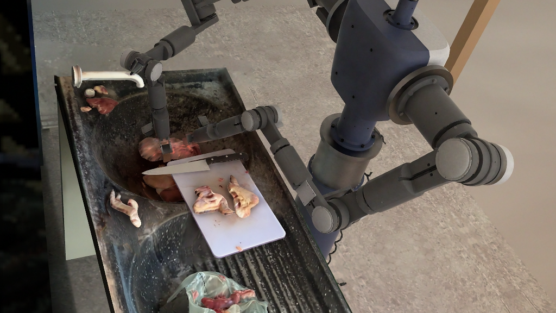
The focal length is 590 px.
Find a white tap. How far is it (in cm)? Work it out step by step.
Position in the image: (108, 75)
Edge pixels: (71, 76), (139, 76)
Span in the image = 139 - 71 = 68 px
Physical span ≈ 15.9 cm
Depth = focal length · physical span / span in the image = 590 · 15.9 / 68 = 138.0 cm
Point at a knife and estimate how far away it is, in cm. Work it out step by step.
Position in the image: (174, 169)
Edge pixels: (152, 174), (248, 156)
Span in the image = √((248 - 152)² + (174 - 156)²) = 98 px
Physical span ≈ 27.3 cm
Depth = focal length · physical span / span in the image = 590 · 27.3 / 98 = 164.4 cm
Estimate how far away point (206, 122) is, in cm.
171.1
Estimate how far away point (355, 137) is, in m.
1.648
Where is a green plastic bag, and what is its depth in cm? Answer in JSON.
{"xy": [202, 281], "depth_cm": 139.4}
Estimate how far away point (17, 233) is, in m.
1.377
